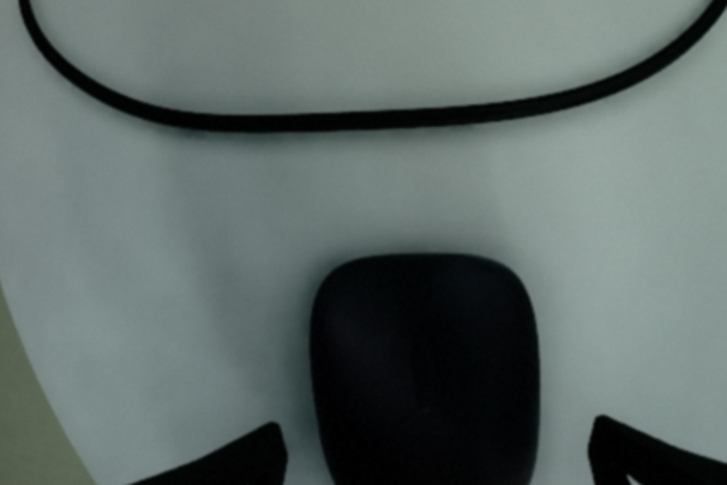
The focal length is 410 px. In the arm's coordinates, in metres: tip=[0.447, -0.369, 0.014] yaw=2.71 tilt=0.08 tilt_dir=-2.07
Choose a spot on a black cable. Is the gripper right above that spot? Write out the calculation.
Black cable: at (710, 11)
Going straight down, the gripper lands at: (436, 398)
Error right in the image ≈ 0.094 m
Error up in the image ≈ 0.133 m
Image right, in the arm's axes = (cos(yaw), sin(yaw)) = (cos(2.71), sin(2.71)) = (-0.908, 0.418)
Image up, in the arm's axes = (-sin(yaw), cos(yaw)) = (-0.418, -0.908)
Move = error right · image right + error up · image up = 0.094 · (-0.908, 0.418) + 0.133 · (-0.418, -0.908) = (-0.141, -0.081) m
Target = tip + move = (0.447, -0.369) + (-0.141, -0.081) = (0.306, -0.450) m
Length of the move = √((-0.141)² + (-0.081)²) = 0.163 m
Lined up (within 0.02 m)? 0.163 ≥ 0.02, so no
